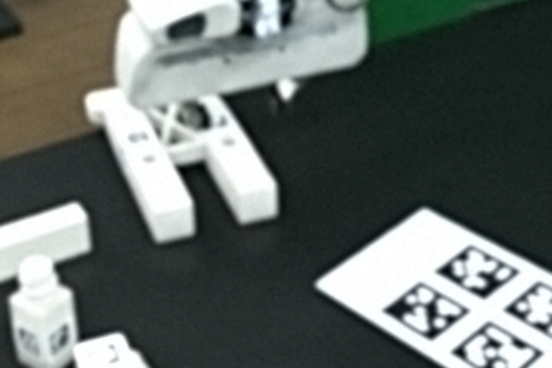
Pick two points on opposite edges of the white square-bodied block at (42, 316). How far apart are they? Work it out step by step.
Real size ≈ 4.1 cm
Edges: (13, 320), (72, 313)
Size in pixels = √((72 - 13)² + (320 - 313)²) = 59 px
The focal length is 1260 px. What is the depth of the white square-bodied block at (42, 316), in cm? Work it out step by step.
Depth = focal length × real size / size in pixels = 1260 × 4.1 / 59 = 87.6 cm
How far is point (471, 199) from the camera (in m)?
1.023
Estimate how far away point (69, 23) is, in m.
2.911
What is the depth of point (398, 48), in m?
1.245
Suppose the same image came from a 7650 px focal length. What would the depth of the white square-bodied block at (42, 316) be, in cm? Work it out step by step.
Depth = focal length × real size / size in pixels = 7650 × 4.1 / 59 = 531.6 cm
